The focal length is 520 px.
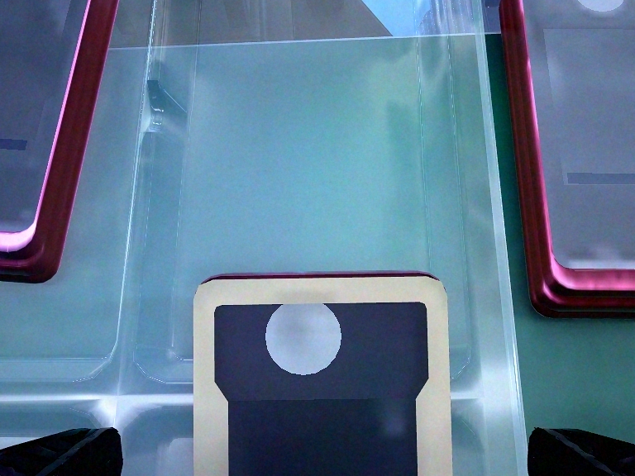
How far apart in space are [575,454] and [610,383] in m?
0.085

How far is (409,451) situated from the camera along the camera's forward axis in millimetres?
104

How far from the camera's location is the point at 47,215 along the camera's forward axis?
137 millimetres

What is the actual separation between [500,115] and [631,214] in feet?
0.160

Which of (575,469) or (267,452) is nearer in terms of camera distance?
(575,469)

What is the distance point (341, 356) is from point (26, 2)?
13.7 centimetres

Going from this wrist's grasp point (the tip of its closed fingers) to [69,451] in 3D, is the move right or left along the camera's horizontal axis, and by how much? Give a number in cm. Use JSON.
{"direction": "left", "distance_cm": 3.4}

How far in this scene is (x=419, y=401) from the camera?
103 mm

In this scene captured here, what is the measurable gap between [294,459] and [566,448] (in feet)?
0.175

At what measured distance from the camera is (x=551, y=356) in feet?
0.465

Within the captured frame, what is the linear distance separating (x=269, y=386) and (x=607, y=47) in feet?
0.434

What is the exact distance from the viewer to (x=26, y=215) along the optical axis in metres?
0.134

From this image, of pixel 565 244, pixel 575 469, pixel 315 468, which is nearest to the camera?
pixel 575 469

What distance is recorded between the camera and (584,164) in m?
0.138

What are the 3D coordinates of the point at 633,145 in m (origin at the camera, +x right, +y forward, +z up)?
(0.085, 0.140, 0.025)

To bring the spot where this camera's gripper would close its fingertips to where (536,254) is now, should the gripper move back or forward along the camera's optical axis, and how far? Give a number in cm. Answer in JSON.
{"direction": "forward", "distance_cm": 5.0}

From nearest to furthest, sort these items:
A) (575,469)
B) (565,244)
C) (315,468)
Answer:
1. (575,469)
2. (315,468)
3. (565,244)

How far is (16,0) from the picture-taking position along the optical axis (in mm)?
152

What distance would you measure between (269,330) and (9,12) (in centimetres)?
12.4

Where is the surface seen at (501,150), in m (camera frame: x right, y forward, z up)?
(0.056, 0.159, 0.027)

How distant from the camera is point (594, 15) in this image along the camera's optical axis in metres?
0.152

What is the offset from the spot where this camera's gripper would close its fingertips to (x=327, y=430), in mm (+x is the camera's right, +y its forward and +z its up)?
(1, 16, -6)

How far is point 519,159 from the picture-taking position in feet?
0.497

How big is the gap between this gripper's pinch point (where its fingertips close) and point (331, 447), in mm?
18

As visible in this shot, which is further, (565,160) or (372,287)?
(565,160)

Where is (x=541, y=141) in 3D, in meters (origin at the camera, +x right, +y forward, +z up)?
(0.060, 0.141, 0.026)

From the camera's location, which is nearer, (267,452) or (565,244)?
(267,452)
